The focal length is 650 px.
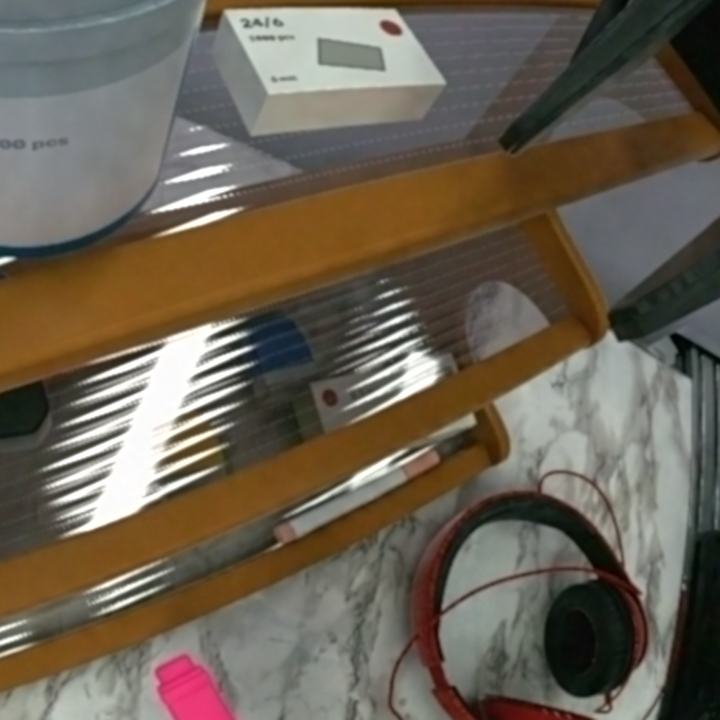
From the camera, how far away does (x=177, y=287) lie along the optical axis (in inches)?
4.82

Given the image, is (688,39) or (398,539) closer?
(688,39)

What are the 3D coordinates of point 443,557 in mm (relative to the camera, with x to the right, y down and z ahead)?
(59, 130, 417)

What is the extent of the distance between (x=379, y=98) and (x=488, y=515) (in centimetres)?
34.4

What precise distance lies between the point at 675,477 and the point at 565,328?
1.099ft

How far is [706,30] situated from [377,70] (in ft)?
0.32

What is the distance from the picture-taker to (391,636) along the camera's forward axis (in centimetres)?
42.2

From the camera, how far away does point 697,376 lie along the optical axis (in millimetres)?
669

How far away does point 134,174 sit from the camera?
110mm

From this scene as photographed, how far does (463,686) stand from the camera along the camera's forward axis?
1.414 feet

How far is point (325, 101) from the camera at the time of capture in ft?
0.49

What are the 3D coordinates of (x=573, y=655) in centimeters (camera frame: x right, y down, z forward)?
(17.4, 22.4, 45.2)

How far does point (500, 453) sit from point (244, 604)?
0.684ft

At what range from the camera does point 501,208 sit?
0.17 meters

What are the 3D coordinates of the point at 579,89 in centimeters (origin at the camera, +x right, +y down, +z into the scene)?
(4.8, -5.4, 12.2)

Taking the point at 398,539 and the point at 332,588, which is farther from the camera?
the point at 398,539

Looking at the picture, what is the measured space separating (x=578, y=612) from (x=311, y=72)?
0.45m

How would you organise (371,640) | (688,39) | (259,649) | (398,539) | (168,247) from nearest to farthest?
(168,247)
(688,39)
(259,649)
(371,640)
(398,539)

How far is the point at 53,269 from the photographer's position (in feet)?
0.38

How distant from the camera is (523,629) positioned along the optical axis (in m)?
0.47

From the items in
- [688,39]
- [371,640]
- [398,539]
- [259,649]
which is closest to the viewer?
[688,39]

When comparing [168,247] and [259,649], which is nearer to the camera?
[168,247]

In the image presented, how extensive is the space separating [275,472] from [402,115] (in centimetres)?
15.3
